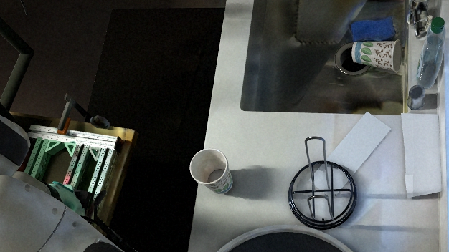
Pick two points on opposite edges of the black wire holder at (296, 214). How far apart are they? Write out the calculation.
Actual span: about 15.6 cm
Edges: (294, 175), (357, 196)
Span in the image = sqrt((357 - 294)^2 + (196 - 175)^2) = 66 px
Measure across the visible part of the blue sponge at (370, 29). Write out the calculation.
Actual span: about 12.8 cm
Edges: (352, 32), (394, 27)
Span in the image = sqrt((394 - 352)^2 + (32 - 27)^2) = 42 px
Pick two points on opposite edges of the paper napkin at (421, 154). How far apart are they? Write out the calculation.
Actual span: about 8.1 cm
Edges: (405, 155), (440, 153)
Span in the image = sqrt((440 - 405)^2 + (155 - 153)^2) = 35 px
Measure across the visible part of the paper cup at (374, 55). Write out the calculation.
Actual span: about 15.0 cm
Edges: (352, 55), (401, 55)
Span in the image = 401 - 352 = 49 px
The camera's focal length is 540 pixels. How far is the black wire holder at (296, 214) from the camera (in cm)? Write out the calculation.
Depth = focal length * actual span / span in the image = 540 * 15.6 / 66 = 127.6 cm
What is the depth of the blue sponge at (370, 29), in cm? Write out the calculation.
Depth = focal length * actual span / span in the image = 540 * 12.8 / 42 = 164.6 cm
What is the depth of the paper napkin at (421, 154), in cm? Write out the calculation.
Depth = focal length * actual span / span in the image = 540 * 8.1 / 35 = 125.0 cm
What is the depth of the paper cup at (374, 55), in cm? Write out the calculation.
Depth = focal length * actual span / span in the image = 540 * 15.0 / 49 = 165.3 cm
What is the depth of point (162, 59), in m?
2.57
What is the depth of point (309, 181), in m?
1.32
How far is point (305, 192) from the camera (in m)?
1.28
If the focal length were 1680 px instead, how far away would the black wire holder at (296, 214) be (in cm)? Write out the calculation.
Depth = focal length * actual span / span in the image = 1680 * 15.6 / 66 = 397.1 cm
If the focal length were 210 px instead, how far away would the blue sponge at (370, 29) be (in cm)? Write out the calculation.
Depth = focal length * actual span / span in the image = 210 * 12.8 / 42 = 64.0 cm
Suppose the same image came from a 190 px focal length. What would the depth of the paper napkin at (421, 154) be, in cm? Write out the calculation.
Depth = focal length * actual span / span in the image = 190 * 8.1 / 35 = 44.0 cm
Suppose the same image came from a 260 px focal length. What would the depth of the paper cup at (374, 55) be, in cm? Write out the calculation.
Depth = focal length * actual span / span in the image = 260 * 15.0 / 49 = 79.6 cm
